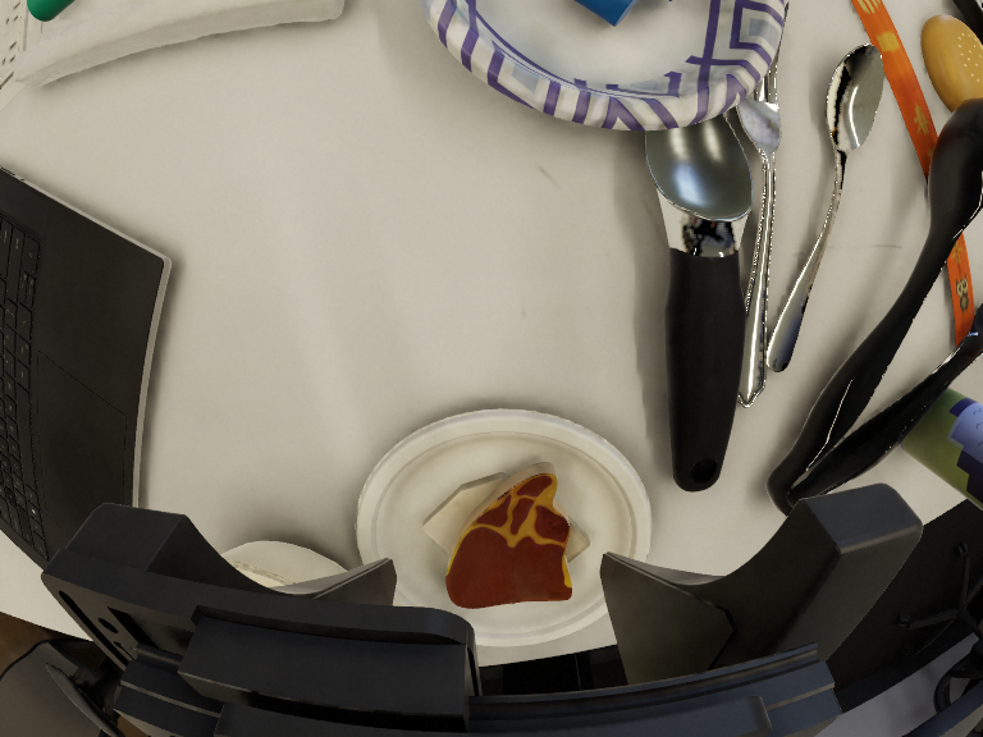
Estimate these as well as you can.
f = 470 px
How far left or right of the fingertips is the beige flat block at (440, 526) in millimetres? Positive means left.
Answer:
+27
How far apart are the fingertips and the silver fork at (754, 379) in millimetres?
Answer:
148
What lateral offset do the fingertips have to make up to be aligned with the ice cream scoop at (713, 324) in millimetres? Count left as positive.
Answer:
-86
The spot at pixel (181, 42) is on the left or the right of the end effector?
Answer:
left
Am I, at my fingertips, closer than 210 mm to the spot at pixel (664, 483)?
Answer:
yes
Nearest to the fingers out of the brown toy steak at (493, 563) and the spot at pixel (77, 358)?
Answer:
brown toy steak at (493, 563)
